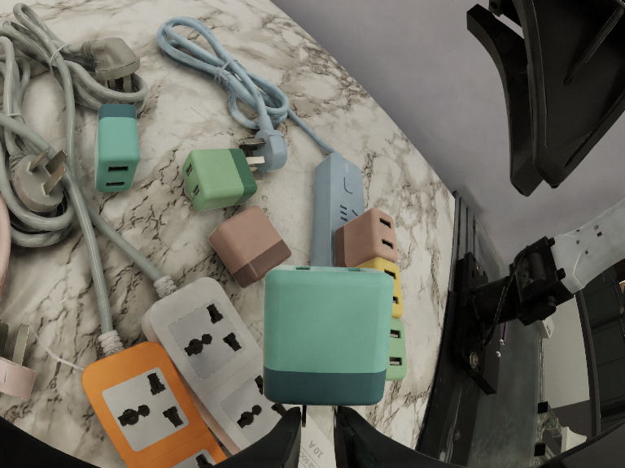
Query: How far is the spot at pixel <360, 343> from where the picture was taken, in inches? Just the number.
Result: 3.5
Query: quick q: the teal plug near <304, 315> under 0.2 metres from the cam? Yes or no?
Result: yes
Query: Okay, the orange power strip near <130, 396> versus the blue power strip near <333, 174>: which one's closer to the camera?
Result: orange power strip
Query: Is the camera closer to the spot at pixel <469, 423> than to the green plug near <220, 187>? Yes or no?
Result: no
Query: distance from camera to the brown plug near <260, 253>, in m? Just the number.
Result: 0.204
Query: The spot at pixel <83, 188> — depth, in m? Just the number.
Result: 0.164
